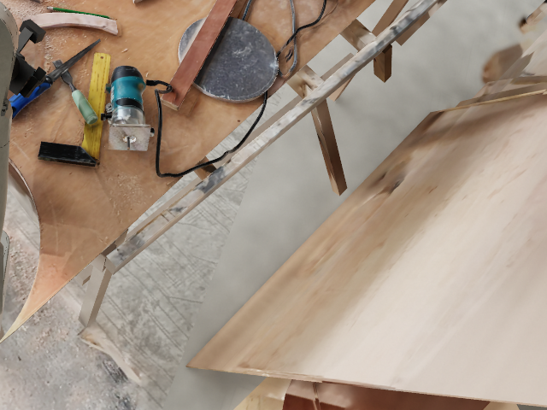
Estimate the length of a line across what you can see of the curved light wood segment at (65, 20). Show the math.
True span ≈ 20.6 cm
Opposite edges: (26, 17), (116, 26)
Span in pixels = √((116 - 26)² + (26 - 17)²) = 90 px
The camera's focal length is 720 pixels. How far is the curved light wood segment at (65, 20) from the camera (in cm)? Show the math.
Depth = focal length · true span / span in pixels = 720 · 20.6 / 90 = 164.8 cm
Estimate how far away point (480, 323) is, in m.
1.554
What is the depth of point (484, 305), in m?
1.604
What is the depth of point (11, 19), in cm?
97.5
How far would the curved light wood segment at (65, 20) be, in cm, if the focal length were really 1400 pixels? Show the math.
Depth = focal length · true span / span in pixels = 1400 · 20.6 / 90 = 320.4 cm
